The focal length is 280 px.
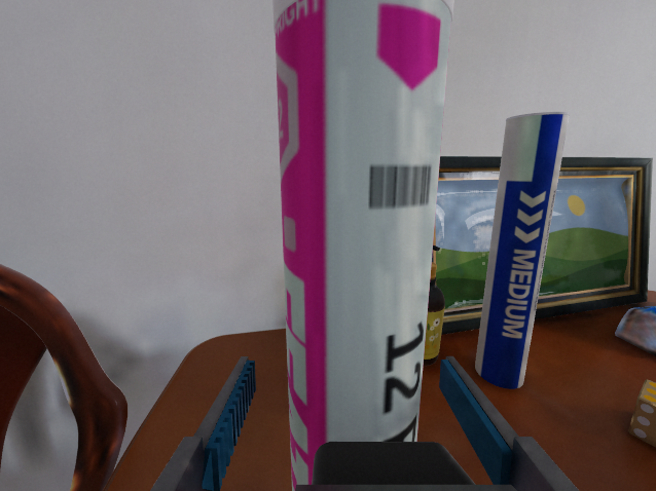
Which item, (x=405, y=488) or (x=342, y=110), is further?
(x=342, y=110)

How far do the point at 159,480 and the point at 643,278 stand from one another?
3.328ft

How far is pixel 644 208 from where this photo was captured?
25.83 inches

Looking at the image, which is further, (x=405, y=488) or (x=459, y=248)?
(x=459, y=248)

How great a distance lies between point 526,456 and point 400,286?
59 millimetres

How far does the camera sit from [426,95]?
8.8cm

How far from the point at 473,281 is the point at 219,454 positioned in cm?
59.2

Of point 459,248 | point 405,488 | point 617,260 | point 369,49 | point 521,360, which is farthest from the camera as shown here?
point 617,260

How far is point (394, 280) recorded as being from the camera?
0.102 meters

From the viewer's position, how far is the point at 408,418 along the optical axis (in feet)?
0.415

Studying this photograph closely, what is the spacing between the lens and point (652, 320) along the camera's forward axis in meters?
0.506

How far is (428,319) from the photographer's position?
458 mm

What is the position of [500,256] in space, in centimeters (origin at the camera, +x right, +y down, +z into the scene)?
(25.1, 1.4, 40.2)

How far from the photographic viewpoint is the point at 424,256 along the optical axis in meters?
0.108

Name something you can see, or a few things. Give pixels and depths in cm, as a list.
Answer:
- blue tissue pack (652, 330): 50.7 cm

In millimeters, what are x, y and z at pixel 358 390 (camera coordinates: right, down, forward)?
(12, 57, 113)

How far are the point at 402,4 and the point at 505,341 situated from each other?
18.60 inches

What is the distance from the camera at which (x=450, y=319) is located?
0.568 metres
